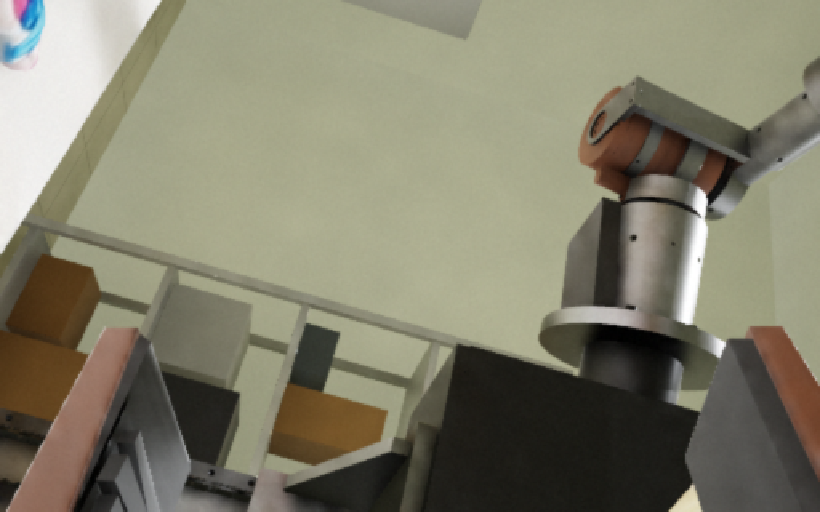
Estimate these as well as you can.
From the hand's current position, point <4, 26> is to the left.
Moving straight along its axis, the tool tip reaches the level of point <4, 26> after 27 cm.
